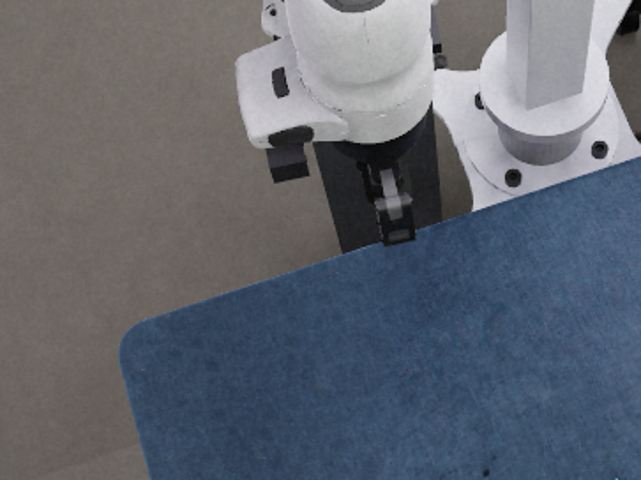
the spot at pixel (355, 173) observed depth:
173 cm.
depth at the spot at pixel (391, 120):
94 cm.
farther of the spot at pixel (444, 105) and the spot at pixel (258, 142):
The spot at pixel (444, 105).
